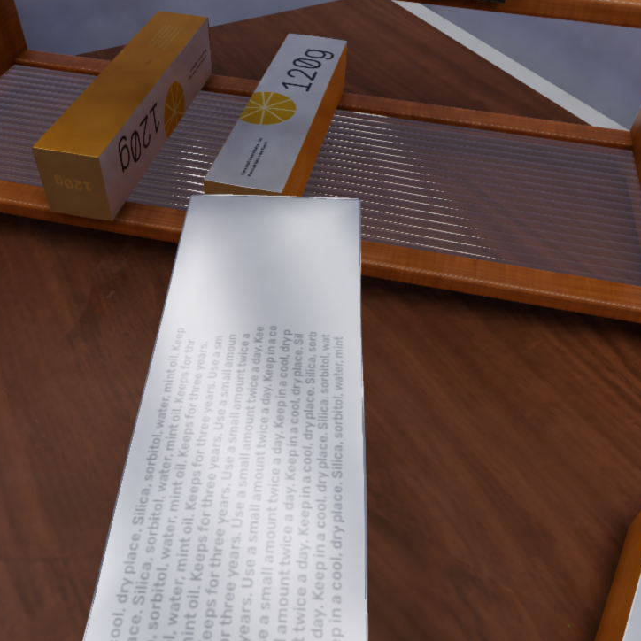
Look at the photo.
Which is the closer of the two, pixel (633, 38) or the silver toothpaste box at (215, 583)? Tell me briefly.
Looks like the silver toothpaste box at (215, 583).

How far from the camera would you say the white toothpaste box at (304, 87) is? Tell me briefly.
Looks like 414 millimetres.

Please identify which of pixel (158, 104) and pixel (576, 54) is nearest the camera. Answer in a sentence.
Pixel (158, 104) is closest.

